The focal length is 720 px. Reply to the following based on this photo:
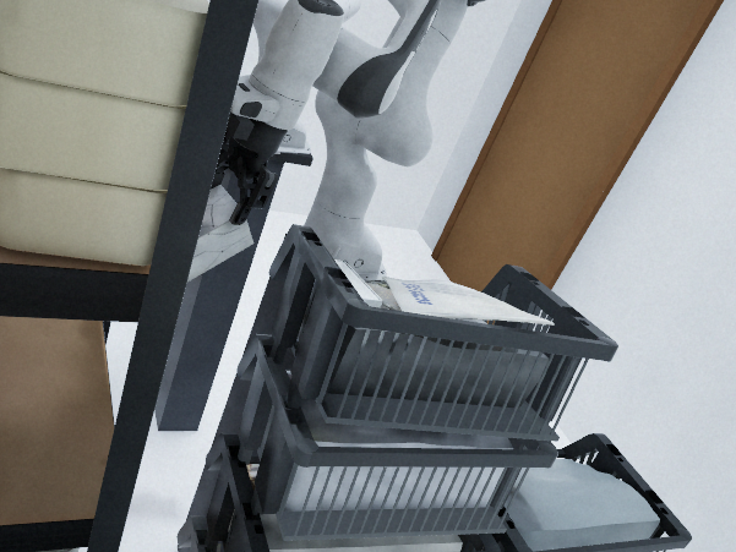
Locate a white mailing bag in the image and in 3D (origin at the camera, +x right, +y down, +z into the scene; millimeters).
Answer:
(446, 295), at (118, 30, 1101)

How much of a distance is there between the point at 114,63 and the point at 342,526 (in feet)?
2.44

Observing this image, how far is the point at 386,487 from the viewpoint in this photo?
1073 mm

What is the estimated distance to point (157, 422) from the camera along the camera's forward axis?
2489mm

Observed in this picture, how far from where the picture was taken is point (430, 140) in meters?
1.37

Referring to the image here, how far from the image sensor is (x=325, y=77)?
41.04 inches

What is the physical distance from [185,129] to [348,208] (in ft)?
2.95

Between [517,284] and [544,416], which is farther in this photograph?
[517,284]

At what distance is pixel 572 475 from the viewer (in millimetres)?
1482

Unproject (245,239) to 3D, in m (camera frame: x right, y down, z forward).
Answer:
(-0.193, -0.058, 1.130)

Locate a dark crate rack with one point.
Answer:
[304, 260]

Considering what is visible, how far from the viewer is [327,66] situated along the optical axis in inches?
40.68

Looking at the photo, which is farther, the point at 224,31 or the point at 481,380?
the point at 481,380

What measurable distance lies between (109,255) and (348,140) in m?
0.85

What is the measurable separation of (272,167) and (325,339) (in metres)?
1.18

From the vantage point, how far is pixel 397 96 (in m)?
1.34

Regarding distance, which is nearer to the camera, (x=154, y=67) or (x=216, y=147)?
(x=154, y=67)

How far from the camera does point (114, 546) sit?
830 millimetres

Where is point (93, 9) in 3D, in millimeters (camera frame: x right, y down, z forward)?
(-193, -188, 499)
